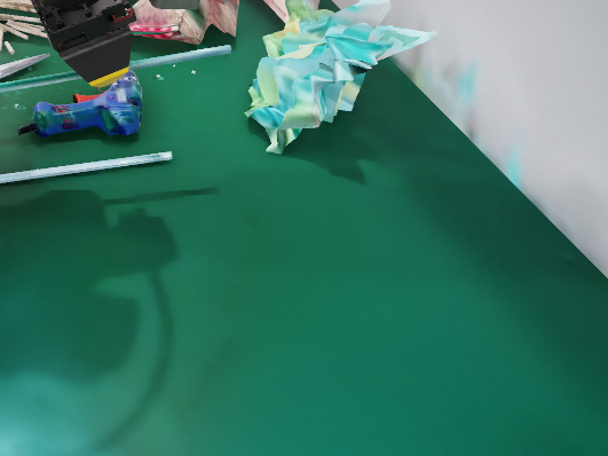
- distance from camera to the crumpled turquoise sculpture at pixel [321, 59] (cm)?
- 93.6 cm.
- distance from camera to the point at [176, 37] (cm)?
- 103.1 cm.
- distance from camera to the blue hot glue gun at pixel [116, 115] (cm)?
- 87.8 cm.
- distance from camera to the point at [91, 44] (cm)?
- 73.0 cm.
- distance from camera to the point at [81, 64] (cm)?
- 73.6 cm.
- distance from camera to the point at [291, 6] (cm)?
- 103.9 cm.
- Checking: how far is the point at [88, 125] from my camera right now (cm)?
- 88.6 cm.
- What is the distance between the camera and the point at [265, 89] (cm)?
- 97.1 cm.
